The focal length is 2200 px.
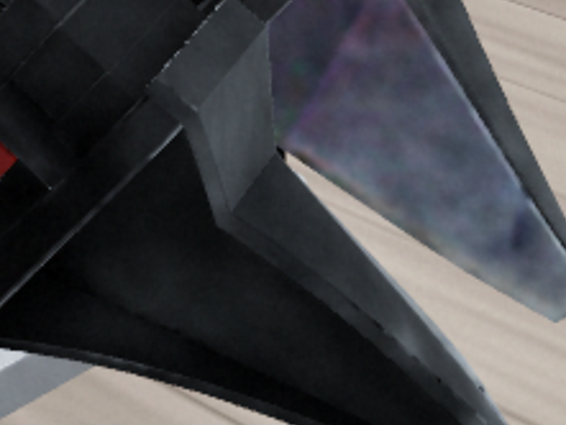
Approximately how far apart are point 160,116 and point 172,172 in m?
0.03

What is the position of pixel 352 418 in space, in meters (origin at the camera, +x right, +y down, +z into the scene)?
(0.009, 0.028, 0.297)

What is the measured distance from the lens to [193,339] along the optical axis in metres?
0.30

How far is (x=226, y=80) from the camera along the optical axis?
0.26 meters

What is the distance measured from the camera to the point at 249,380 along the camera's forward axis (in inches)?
11.62

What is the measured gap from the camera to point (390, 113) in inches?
12.99

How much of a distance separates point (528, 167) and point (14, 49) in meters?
0.10

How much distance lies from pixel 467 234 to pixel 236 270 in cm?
5.6

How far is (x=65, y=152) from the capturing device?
0.26 meters

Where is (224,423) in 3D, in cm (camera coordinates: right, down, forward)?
(-5.1, 18.3, 190.4)

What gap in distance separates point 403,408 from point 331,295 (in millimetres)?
26

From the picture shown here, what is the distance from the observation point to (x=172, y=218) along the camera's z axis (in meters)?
0.28

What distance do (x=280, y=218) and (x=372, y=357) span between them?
29mm

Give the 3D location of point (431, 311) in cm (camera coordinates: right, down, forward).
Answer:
(13.8, 9.1, 203.6)

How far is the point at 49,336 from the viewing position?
28.7 centimetres

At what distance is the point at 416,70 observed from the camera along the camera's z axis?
12.81 inches

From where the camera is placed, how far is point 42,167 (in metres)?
0.25
